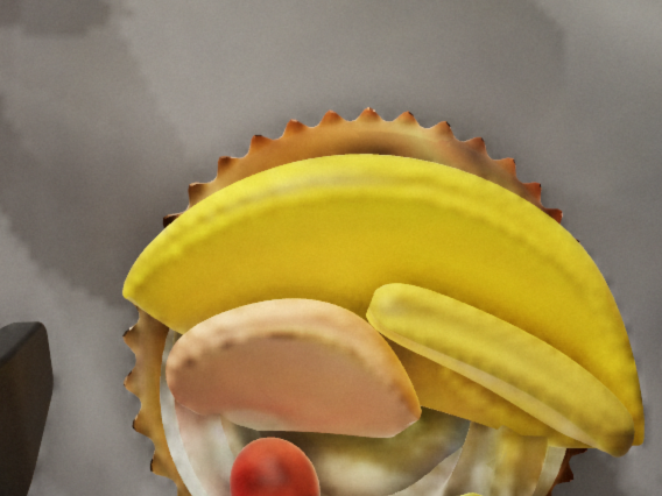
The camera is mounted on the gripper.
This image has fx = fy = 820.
<question>Camera-to-point at <540, 54> range? Tell me briefly.</question>
<answer>The point at <540, 54> sits about 15.4 centimeters away.</answer>
<question>If you measured from the camera, how much farther would the point at <508, 72> be than the point at <155, 430>? Tell me briefly.</question>
<answer>The point at <508, 72> is 4.4 centimeters farther back.</answer>
<question>Which is the far one, the point at <223, 218> or the point at <148, 366>? Tell me briefly.</question>
<answer>That's the point at <148, 366>.</answer>
<question>Give me the range from the camera to the cupcake at pixel <349, 397>. Tell me briefly.</question>
<answer>Somewhere near 9.0 centimeters.</answer>
